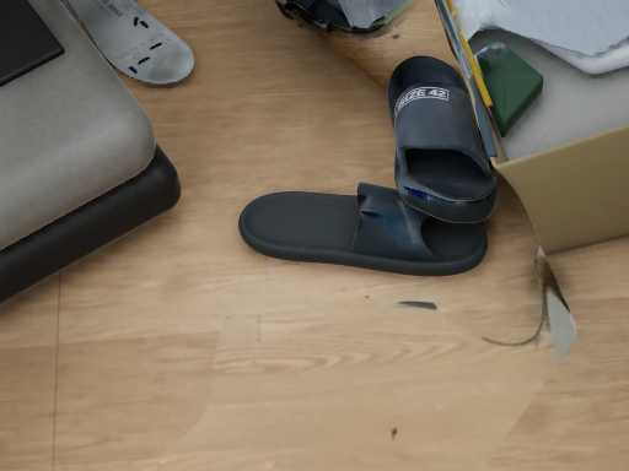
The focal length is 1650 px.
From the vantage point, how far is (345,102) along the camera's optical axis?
1917 mm

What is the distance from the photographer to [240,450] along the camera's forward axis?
1675 mm

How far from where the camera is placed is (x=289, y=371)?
5.651 feet

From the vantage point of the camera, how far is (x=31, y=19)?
5.782 feet

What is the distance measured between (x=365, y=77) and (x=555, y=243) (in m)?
0.328

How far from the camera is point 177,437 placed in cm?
168.9

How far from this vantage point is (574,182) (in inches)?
65.90

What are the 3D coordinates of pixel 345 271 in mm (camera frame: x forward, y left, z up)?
(1786, -34, -39)

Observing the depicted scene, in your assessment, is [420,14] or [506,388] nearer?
[506,388]

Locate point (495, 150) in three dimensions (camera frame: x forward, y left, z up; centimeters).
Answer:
(164.5, -18.0, 8.5)

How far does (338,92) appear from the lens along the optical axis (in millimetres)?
1926

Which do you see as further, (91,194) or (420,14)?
(420,14)

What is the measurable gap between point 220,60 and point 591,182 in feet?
1.676

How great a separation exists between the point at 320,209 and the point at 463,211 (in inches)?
7.31

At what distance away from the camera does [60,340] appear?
5.790 ft

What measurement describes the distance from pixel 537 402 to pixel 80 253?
1.648 feet

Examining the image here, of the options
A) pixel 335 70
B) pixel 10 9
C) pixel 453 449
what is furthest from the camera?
pixel 335 70
